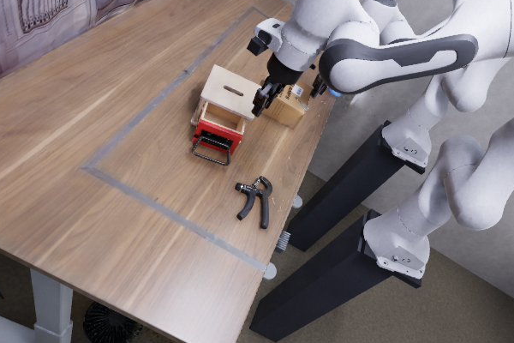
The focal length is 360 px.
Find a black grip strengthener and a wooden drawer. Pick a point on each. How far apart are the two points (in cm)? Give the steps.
Black grip strengthener: at (257, 192), depth: about 96.2 cm
Wooden drawer: at (214, 129), depth: about 93.1 cm
Gap in the image plane: about 19.4 cm
Depth gap = 96.2 - 93.1 = 3.1 cm
Straight-line distance = sqrt(gap in the image plane^2 + depth gap^2) = sqrt(19.4^2 + 3.1^2) = 19.6 cm
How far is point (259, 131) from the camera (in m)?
1.129
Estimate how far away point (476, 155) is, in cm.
84.7
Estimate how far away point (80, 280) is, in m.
0.673
